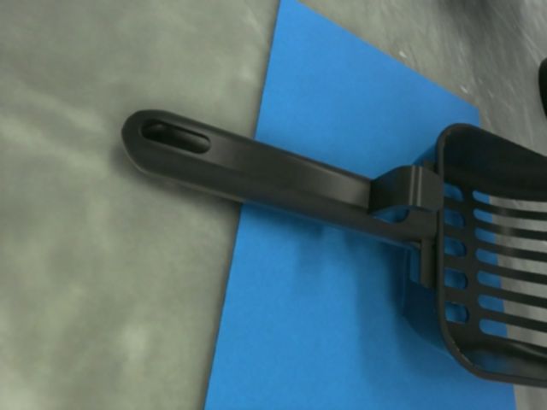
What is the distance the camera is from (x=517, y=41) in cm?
23.7

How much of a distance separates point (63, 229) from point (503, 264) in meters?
0.233

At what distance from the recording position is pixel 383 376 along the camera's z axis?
3.54 inches

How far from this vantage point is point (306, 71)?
0.353 ft

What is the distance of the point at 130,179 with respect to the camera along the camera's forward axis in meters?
0.074

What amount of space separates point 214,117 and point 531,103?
0.316 m

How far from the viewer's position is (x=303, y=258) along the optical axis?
0.086m

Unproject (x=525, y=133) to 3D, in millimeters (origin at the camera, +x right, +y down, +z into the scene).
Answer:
(229, -65, 198)

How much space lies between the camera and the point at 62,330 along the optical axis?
60mm

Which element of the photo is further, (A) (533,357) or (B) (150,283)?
(A) (533,357)

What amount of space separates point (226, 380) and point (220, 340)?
0.039 feet

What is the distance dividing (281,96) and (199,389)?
0.378 ft

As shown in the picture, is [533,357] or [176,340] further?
[533,357]

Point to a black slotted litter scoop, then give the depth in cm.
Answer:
[235,158], 7.0 cm

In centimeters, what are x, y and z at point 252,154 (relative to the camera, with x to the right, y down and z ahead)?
(-0.7, -1.7, 7.1)

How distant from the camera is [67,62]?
0.074 meters

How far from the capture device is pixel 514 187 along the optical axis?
0.414 feet

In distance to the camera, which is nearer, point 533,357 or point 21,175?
point 21,175
